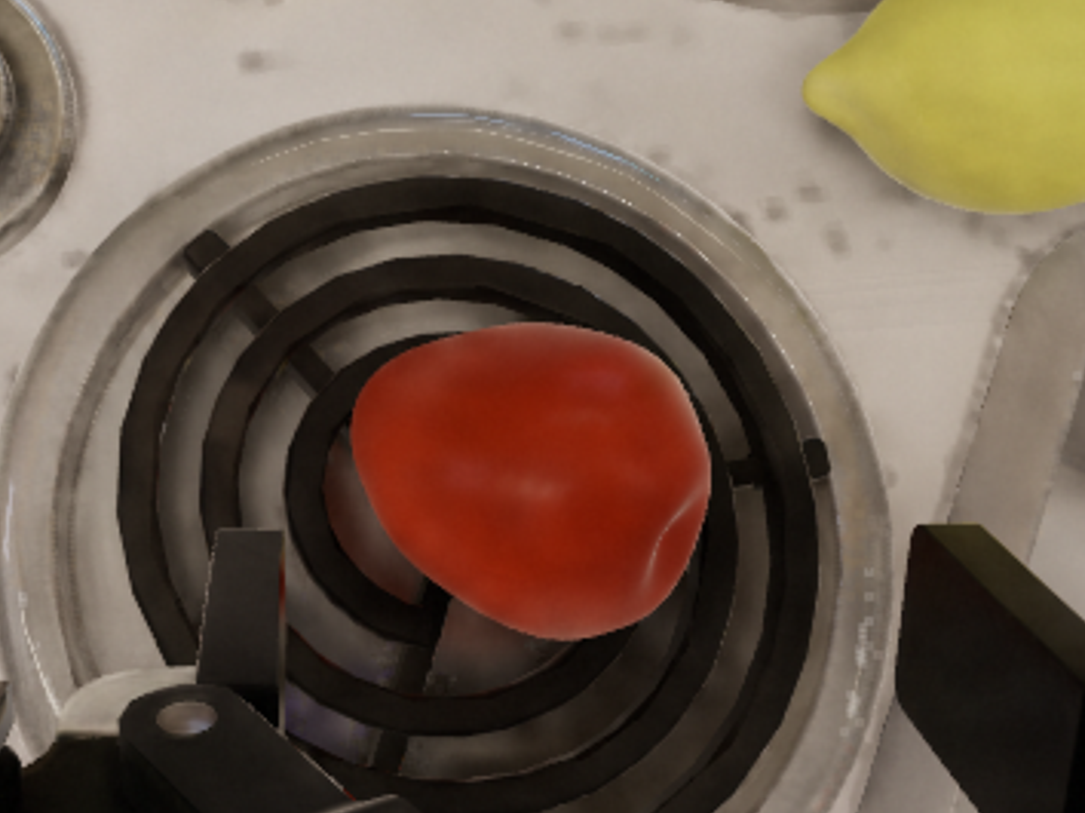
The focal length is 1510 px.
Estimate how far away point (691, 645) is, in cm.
21.1
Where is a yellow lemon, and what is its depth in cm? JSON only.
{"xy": [1009, 29], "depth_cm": 21.3}
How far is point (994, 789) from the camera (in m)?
0.143
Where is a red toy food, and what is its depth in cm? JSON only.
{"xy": [553, 489], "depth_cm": 17.3}
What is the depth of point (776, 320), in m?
0.227
